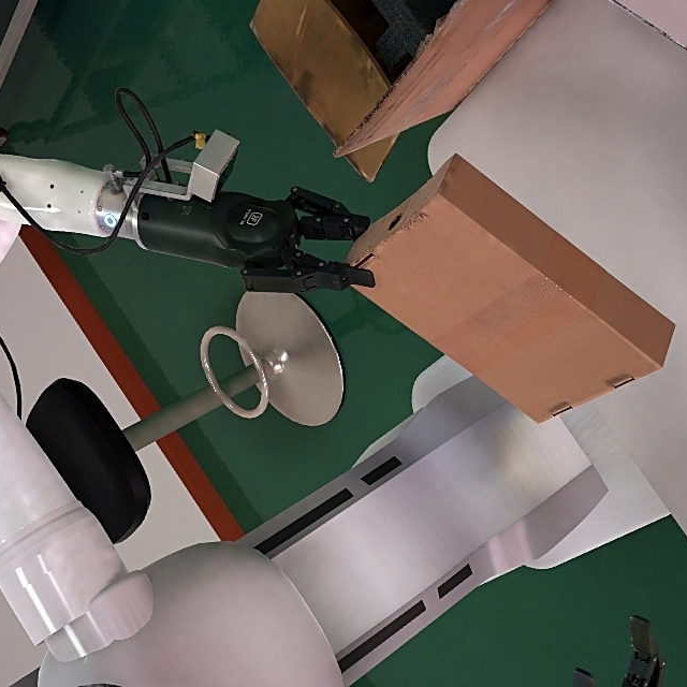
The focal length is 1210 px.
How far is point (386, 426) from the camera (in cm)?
286.2
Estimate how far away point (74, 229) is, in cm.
121.5
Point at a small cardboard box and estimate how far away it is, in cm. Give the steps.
Location: (540, 311)
Opposite edges: (392, 210), (618, 387)
Span in pixels = √((618 − 392)² + (387 − 210)²) = 287 px
Actual span ≈ 25.2 cm
Distance from the camera = focal length × actual span / span in pixels = 1210 × 25.2 / 287 = 106.2 cm
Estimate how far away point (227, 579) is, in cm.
134.9
